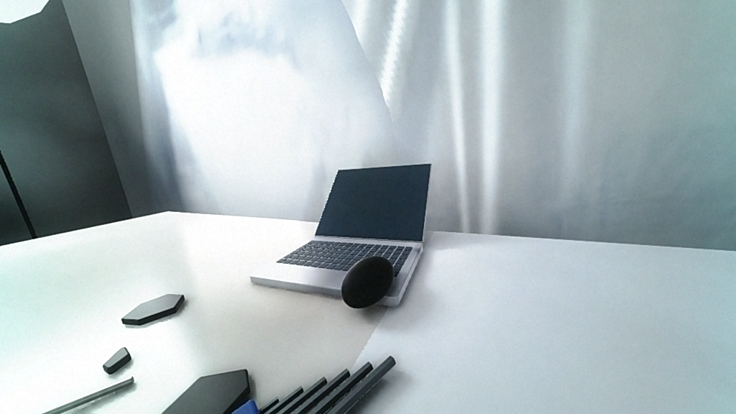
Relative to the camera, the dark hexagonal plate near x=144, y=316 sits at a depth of 29.0 centimeters.
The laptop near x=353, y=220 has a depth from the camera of 50.9 centimeters.
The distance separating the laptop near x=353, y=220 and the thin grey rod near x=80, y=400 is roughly 40.3 centimeters.
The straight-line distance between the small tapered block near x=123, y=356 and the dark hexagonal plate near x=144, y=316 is 7.3 centimeters.
